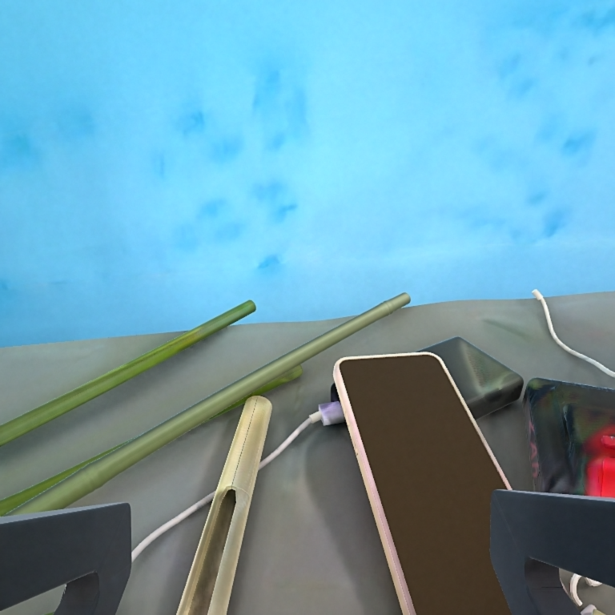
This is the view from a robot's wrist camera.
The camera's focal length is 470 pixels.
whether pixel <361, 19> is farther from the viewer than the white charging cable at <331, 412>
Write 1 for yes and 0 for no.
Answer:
1
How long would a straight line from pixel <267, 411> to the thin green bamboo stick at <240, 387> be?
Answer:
25 millimeters.
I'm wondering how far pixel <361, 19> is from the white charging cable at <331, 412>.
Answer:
698 millimeters.
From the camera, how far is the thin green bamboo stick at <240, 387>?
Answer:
329 millimeters.
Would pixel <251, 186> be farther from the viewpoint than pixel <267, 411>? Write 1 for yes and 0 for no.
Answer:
1
